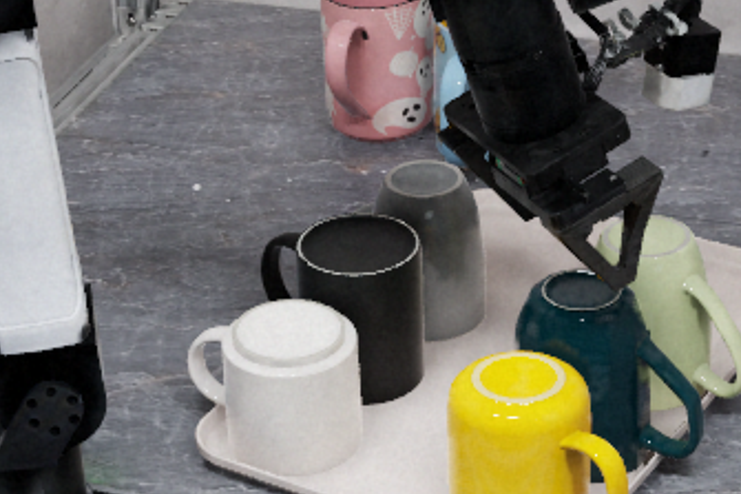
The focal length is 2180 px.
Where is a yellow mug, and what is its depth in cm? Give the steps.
Position in the image: (523, 437)
Endpoints: (447, 454), (619, 454)
Size in pixels = 619 − 447 = 172 px
Real size ≈ 10.2 cm
Depth = focal length × real size / size in pixels = 2180 × 10.2 / 172 = 129.3 cm
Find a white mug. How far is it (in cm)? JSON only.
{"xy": [284, 348], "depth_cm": 133.1}
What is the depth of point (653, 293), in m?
1.335
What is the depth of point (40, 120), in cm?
116.3
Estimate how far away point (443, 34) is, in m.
1.616
